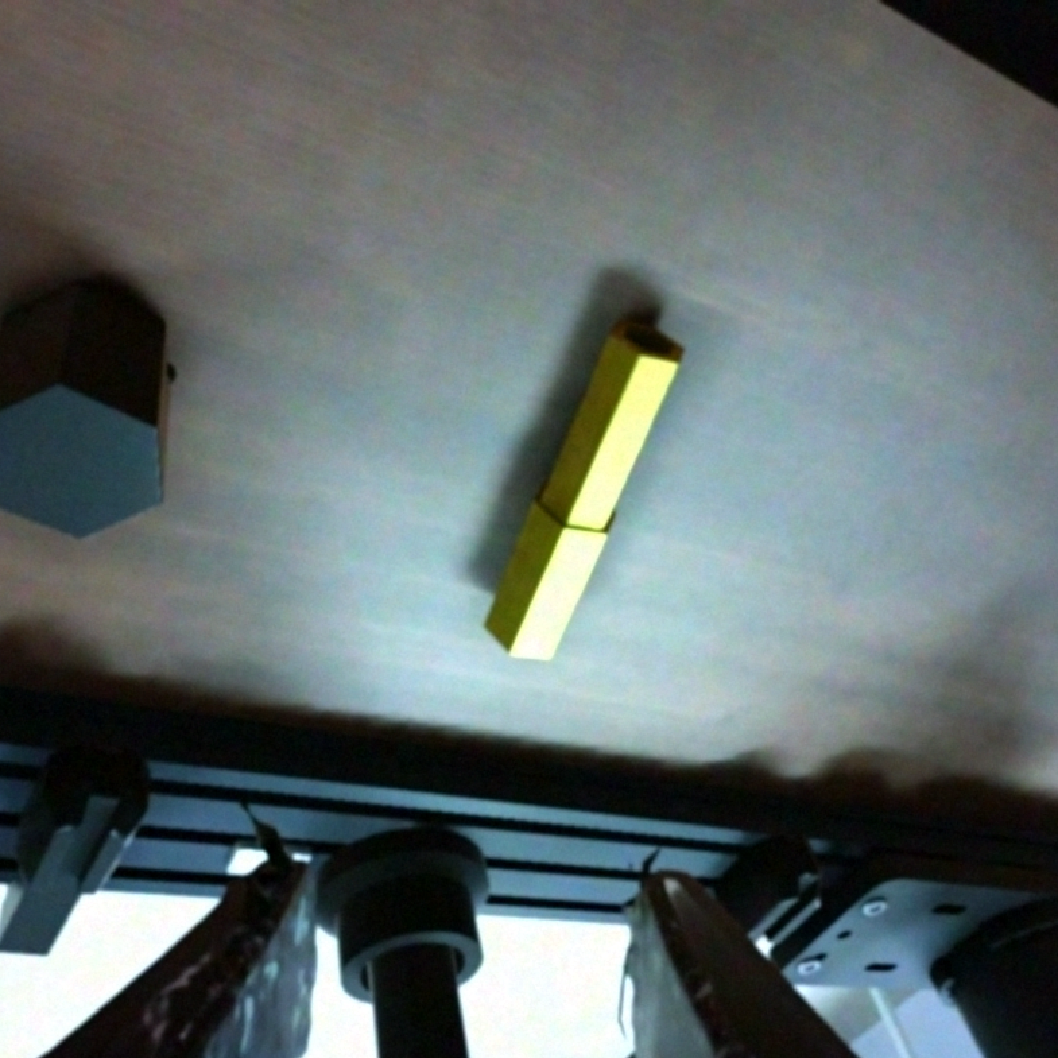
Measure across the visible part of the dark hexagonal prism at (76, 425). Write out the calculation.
Actual size ≈ 4.6 cm
Opposite edges: (45, 526), (117, 296)
Apparent size = √((117 - 45)² + (526 - 296)²) = 241 px
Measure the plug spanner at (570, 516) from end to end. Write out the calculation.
Actual size ≈ 8.7 cm
Opposite edges: (509, 653), (656, 328)
Apparent size = √((656 - 509)² + (653 - 328)²) = 357 px
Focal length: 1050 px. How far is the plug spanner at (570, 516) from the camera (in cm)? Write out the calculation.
Distance = focal length · actual size / apparent size = 1050 · 8.7 / 357 = 25.6 cm
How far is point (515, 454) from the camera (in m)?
0.247
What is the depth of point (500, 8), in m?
0.182
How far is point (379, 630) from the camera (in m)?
0.277
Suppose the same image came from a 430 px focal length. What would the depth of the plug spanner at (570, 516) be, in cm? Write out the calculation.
Distance = focal length · actual size / apparent size = 430 · 8.7 / 357 = 10.5 cm
